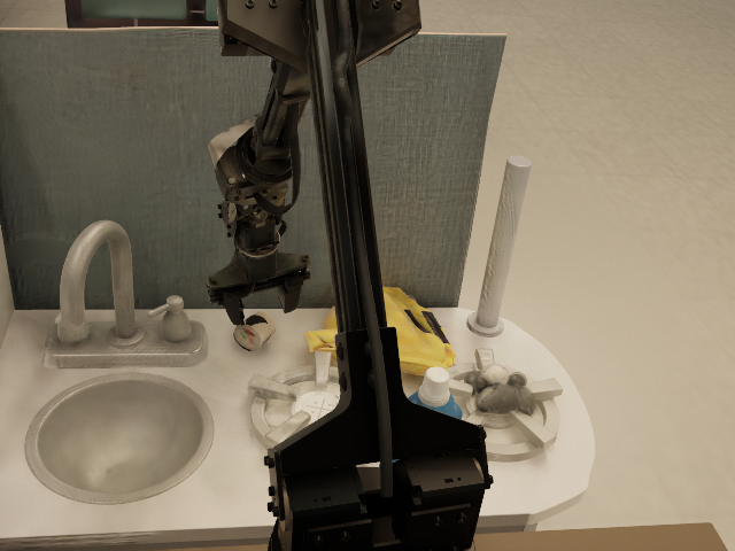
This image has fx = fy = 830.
Prompt: quick check: the spout at (75, 280) or the tap handle at (170, 326) closer to cam?
Response: the spout

Prompt: What distance is the grey plush toy at (502, 393) from the camera at? Give it in cm.
Response: about 77.5 cm

Prompt: Set the gripper width for the sink bowl at (100, 454): how wide is it? Give it in cm.
Response: about 16.0 cm

Prompt: dist the tap handle at (170, 326) to the sink bowl at (100, 454)? Give it in cm.
Response: about 13.6 cm

